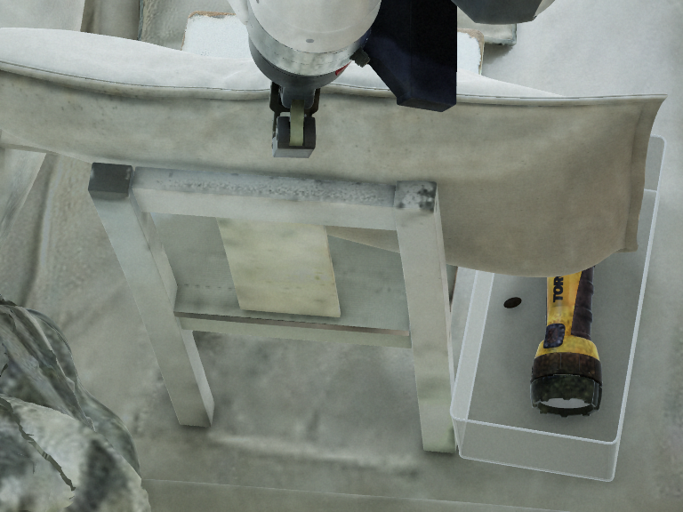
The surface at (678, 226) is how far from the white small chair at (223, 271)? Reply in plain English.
Estimated: 0.50m.
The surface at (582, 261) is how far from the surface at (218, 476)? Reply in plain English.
Estimated: 0.49m.
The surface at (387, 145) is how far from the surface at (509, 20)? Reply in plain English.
Estimated: 0.29m.
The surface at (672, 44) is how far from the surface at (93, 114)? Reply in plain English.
Estimated: 0.81m.
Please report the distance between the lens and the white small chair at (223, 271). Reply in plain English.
I'd estimate 2.19m.
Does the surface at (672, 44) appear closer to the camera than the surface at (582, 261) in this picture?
No.
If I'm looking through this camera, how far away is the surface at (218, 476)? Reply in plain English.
About 2.42m from the camera.
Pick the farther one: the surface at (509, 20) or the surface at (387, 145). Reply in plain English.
The surface at (387, 145) is further away.
